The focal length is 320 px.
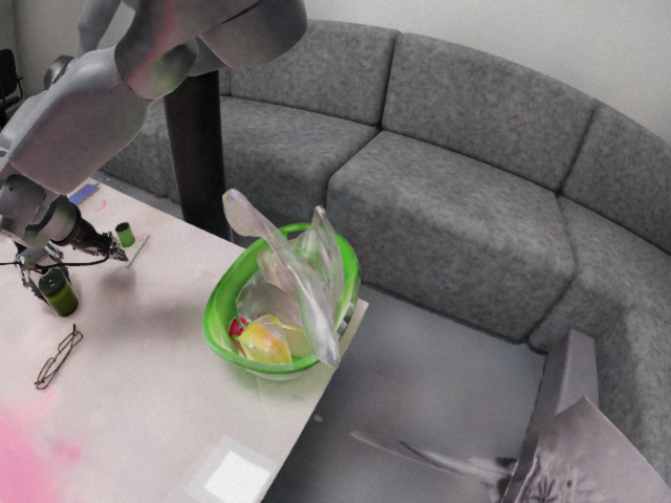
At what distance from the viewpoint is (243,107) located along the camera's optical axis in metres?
1.447

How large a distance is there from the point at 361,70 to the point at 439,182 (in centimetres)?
62.7

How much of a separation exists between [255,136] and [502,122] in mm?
998

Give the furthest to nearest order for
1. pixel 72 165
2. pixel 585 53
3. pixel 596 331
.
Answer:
pixel 585 53 > pixel 596 331 > pixel 72 165

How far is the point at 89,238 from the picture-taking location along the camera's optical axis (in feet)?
1.332

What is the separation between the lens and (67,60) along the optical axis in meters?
0.491

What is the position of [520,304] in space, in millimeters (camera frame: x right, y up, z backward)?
(621, -178, -934)

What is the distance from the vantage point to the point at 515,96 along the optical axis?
3.302ft

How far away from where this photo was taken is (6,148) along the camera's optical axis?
37.7cm

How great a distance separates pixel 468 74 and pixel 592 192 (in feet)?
2.426

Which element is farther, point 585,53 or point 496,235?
point 585,53

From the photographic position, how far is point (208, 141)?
63.3 cm

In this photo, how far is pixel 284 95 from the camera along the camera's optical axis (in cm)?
144.4

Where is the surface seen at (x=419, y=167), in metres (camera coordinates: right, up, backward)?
(0.309, 0.309, -1.107)

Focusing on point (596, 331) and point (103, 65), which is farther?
point (596, 331)

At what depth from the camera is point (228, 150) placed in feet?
3.625

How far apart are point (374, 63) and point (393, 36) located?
0.151 m

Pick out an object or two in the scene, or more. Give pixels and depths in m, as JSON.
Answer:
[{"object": "green cylindrical container", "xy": [126, 231], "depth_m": 0.578}, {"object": "blue rectangular slab", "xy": [86, 194], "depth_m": 0.721}, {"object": "green bottle", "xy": [49, 288], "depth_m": 0.393}, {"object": "clear plastic bag", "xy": [316, 250], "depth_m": 0.418}]
